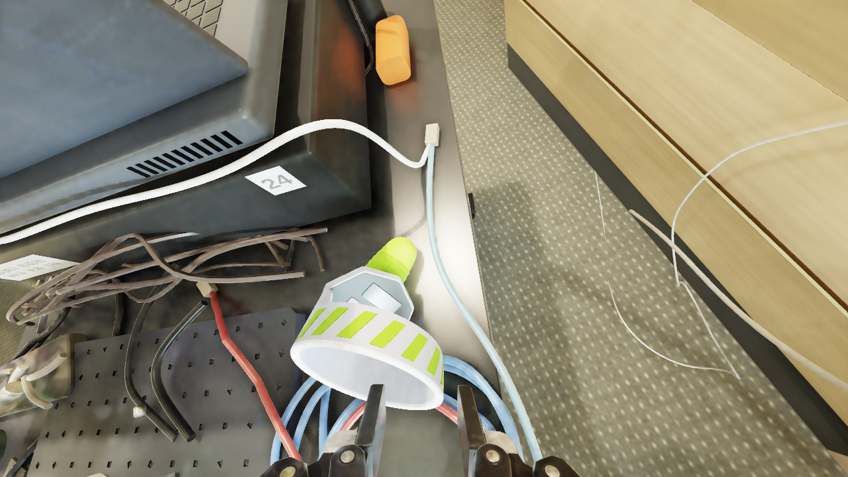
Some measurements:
In the tool frame, the up-or-down offset from the tool line to the spot at pixel (197, 258) is 4.5 centimeters up.
In the wrist camera image, pointing straight at the spot at pixel (381, 83) requires the gripper to move up.
The forward distance from the fingertips along the gripper's axis to the spot at pixel (162, 297) is 17.8 centimeters.
For the fingers to line up with the spot at pixel (162, 297), the hand should shift 29.3 centimeters to the left.
The spot at pixel (197, 258) lies to the gripper's left.
